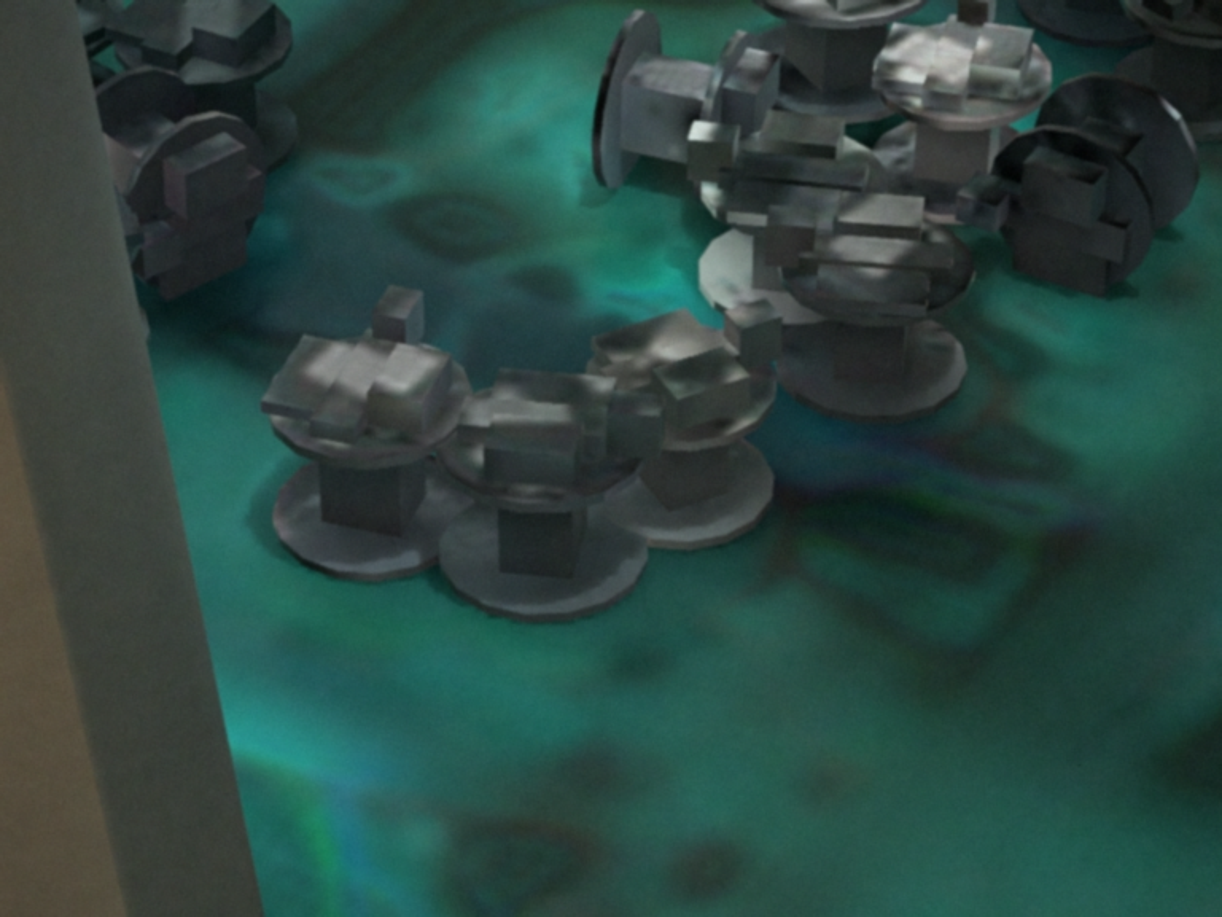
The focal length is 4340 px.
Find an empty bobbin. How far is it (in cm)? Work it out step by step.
Pixel: (395, 502)
Edges: (360, 336), (385, 579)
Apparent size = √((385 - 360)² + (579 - 336)²) = 244 px
Physical size ≈ 3.5 cm
Depth = focal length × physical size / apparent size = 4340 × 3.5 / 244 = 62.3 cm
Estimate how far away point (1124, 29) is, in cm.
74.0
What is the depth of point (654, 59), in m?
0.70
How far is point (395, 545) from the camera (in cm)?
63.0
